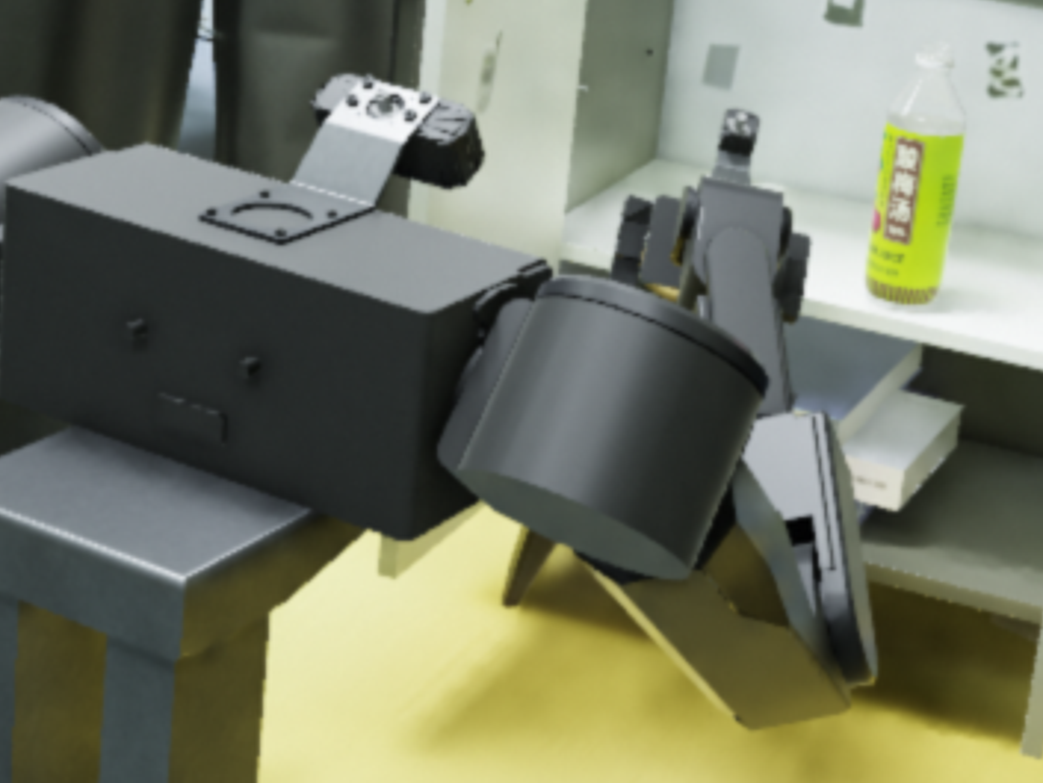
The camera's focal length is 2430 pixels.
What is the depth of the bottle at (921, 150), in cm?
191.0
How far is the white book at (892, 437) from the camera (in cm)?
202.5
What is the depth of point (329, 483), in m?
1.162
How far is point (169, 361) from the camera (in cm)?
119.4
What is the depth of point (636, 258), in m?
1.764
